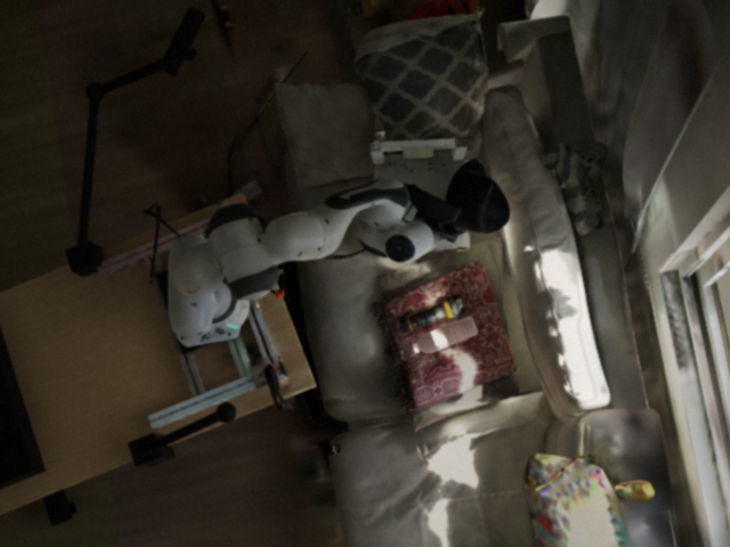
Question: How far away does the sofa back cushion at pixel 560,373 sit from the point where this was shot? Report lengths in centimetres. Roughly is fine. Don't use digits.
Answer: Two hundred eighty-seven centimetres

Question: which is nearer, the beige cushion at pixel 316,137 or the point at 584,463
Answer: The point at 584,463

Question: Depth reading at the plastic bottle at pixel 430,343? Report lengths in centimetres. Roughly is fine. Don't use digits.
Answer: Three hundred fifteen centimetres

Question: Camera-to-point at 96,339 range? Report lengths in centimetres. Roughly is fine. Don't use digits.
Answer: Three hundred five centimetres

Question: What's the distance from my viewpoint to the point at 475,49? Report lengths in centimetres. Roughly is fine. Don't use digits.
Answer: Three hundred seventeen centimetres

